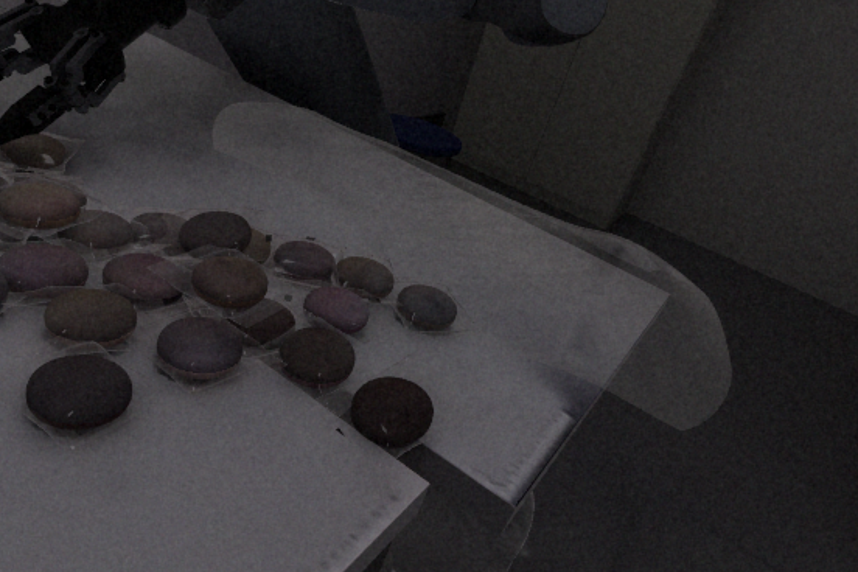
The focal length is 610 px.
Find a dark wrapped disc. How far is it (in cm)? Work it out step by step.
Pixel: (86, 376)
Edges: (44, 430), (105, 349)
Size in the image = sqrt((105 - 44)^2 + (430 - 349)^2) = 101 px
True size ≈ 5.0 cm
Depth = focal length * true size / size in the image = 610 * 5.0 / 101 = 30.2 cm
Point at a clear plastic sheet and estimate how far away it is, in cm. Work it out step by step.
Pixel: (473, 237)
Edges: (213, 142), (731, 368)
Size in the image = sqrt((731 - 213)^2 + (368 - 142)^2) = 565 px
True size ≈ 50.9 cm
Depth = focal length * true size / size in the image = 610 * 50.9 / 565 = 55.0 cm
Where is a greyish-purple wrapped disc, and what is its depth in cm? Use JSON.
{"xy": [216, 348], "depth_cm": 32.6}
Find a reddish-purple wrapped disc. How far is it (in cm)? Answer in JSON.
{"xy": [123, 272], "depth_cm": 36.0}
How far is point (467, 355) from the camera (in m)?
0.43
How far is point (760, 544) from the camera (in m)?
1.39
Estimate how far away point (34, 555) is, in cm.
23.1
